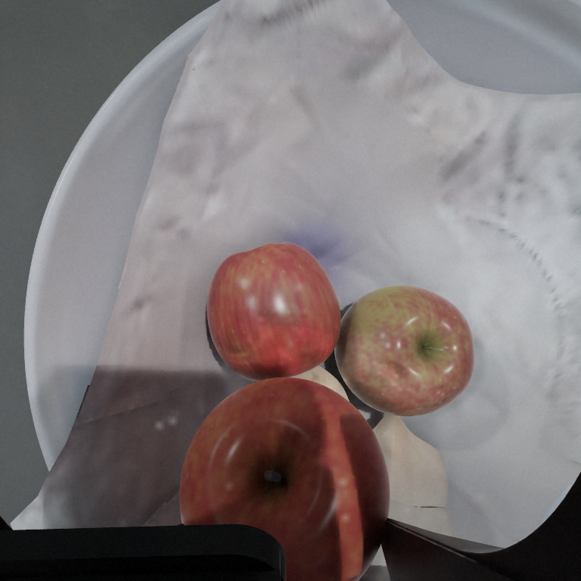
Sideways and up-down adjustment to point the claw at the white bowl @ (76,300)? left by 9.1 cm / up by 7.2 cm
Estimate how far the red apple @ (275,309) sits to the left or right of the gripper tips. left by 0.3 cm
please estimate depth for the red apple @ (275,309) 18.4 cm
How far does the camera sit from the white bowl @ (76,300)? 17.0 cm
Need the vertical delta between the gripper's pointing axis and the red apple @ (275,309) in end-effector coordinates. up by 6.3 cm
